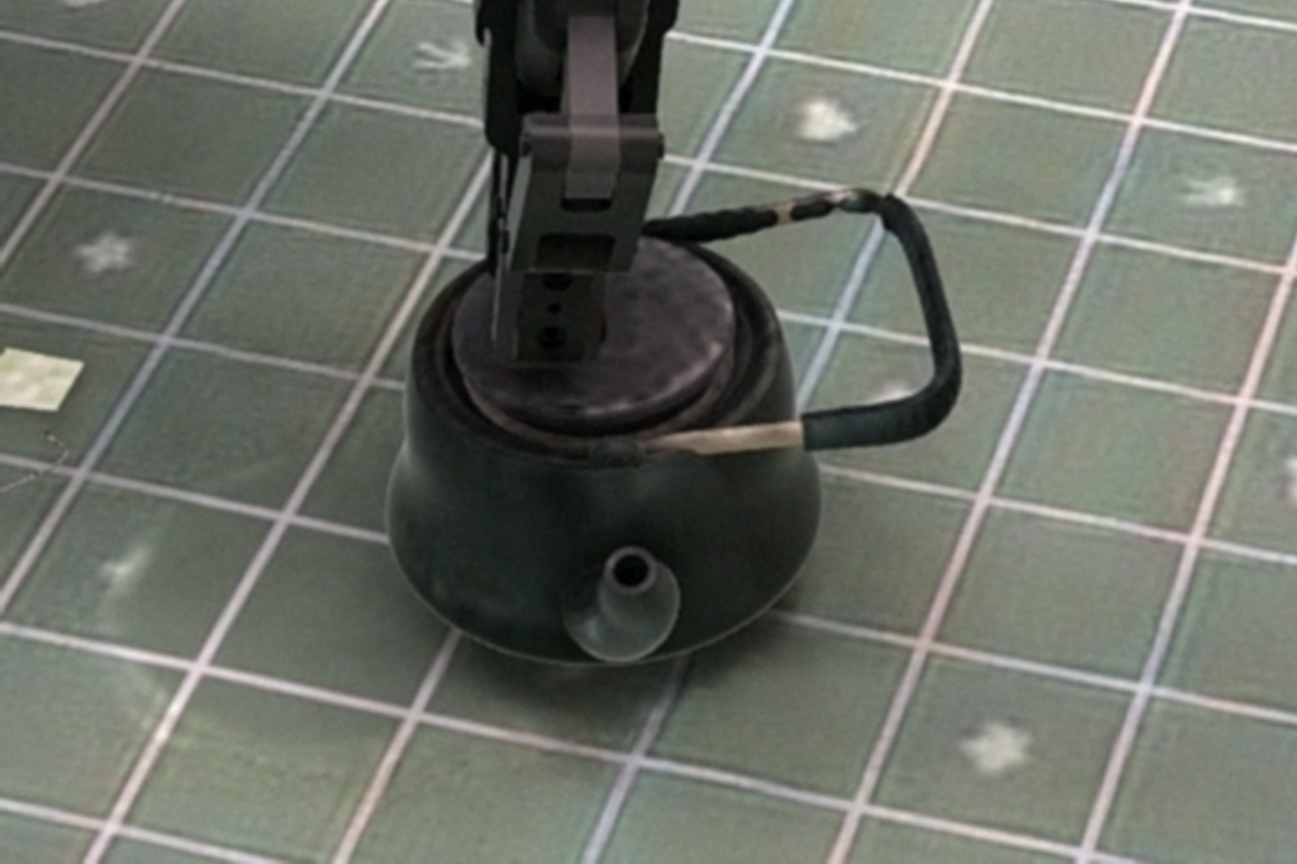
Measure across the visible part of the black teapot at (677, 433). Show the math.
True span ≈ 13.1 cm
Edges: (386, 503), (961, 365)
Apparent span = √((961 - 386)² + (503 - 365)²) = 591 px
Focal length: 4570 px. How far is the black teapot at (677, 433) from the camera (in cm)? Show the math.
Distance = focal length × true span / apparent span = 4570 × 13.1 / 591 = 101.3 cm
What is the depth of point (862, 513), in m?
1.027
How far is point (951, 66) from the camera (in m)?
1.155
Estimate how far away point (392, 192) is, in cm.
111.7
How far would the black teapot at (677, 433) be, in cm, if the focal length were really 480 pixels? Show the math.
Distance = focal length × true span / apparent span = 480 × 13.1 / 591 = 10.6 cm
